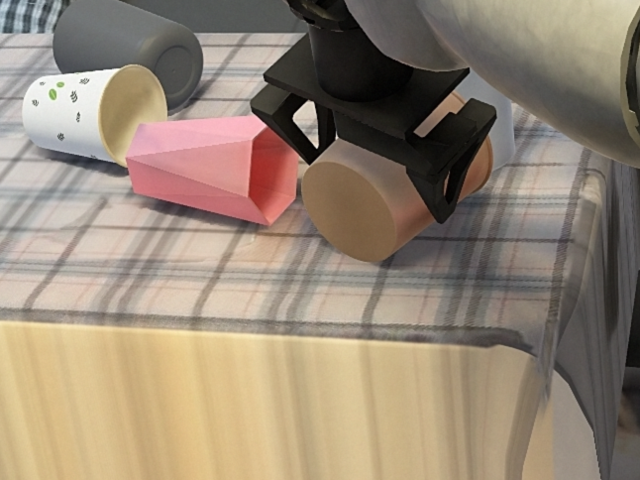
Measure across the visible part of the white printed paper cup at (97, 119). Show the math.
Actual size ≈ 10.3 cm
Edge pixels: (24, 130), (167, 110)
Size in the image = √((167 − 24)² + (130 − 110)²) = 144 px
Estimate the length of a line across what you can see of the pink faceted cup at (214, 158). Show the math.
Actual size ≈ 11.2 cm
Edge pixels: (132, 139), (297, 179)
Size in the image = √((297 − 132)² + (179 − 139)²) = 170 px
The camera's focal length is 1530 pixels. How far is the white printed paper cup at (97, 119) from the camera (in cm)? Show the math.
Depth = focal length × actual size ÷ size in the image = 1530 × 10.3 ÷ 144 = 109.4 cm
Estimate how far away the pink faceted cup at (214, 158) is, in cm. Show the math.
Depth = focal length × actual size ÷ size in the image = 1530 × 11.2 ÷ 170 = 100.8 cm
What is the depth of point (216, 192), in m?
0.979
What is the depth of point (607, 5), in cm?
52.3
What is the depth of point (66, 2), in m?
1.808
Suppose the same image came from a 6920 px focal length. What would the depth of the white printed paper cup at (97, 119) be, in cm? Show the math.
Depth = focal length × actual size ÷ size in the image = 6920 × 10.3 ÷ 144 = 495.0 cm
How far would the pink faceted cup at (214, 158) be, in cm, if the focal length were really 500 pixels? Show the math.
Depth = focal length × actual size ÷ size in the image = 500 × 11.2 ÷ 170 = 32.9 cm
